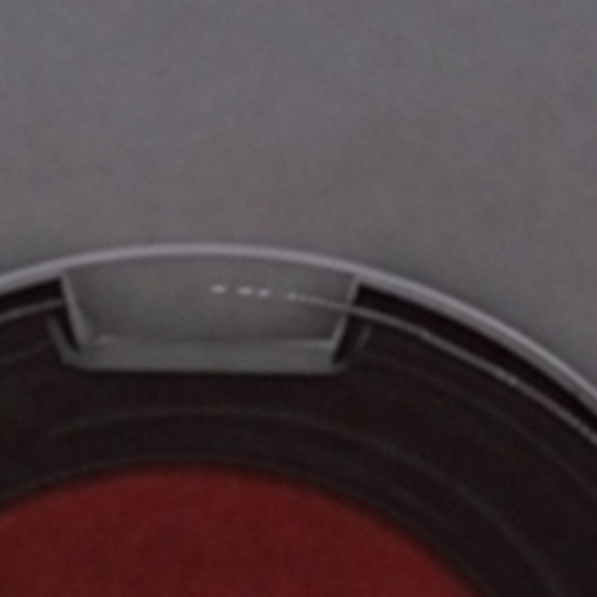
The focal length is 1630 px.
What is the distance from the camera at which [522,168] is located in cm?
8.6

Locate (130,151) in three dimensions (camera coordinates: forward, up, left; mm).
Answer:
(85, 8, 9)

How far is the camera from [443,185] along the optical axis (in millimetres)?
86

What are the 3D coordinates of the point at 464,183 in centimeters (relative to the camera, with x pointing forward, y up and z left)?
(8.6, 0.6, -0.9)

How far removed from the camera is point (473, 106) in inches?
3.36

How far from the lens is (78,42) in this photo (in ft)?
0.275

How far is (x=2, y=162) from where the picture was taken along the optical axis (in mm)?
85

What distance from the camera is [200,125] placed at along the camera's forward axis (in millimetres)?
85

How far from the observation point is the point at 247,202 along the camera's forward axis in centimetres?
8.6

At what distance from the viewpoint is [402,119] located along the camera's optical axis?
0.085m

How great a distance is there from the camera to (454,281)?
0.087m
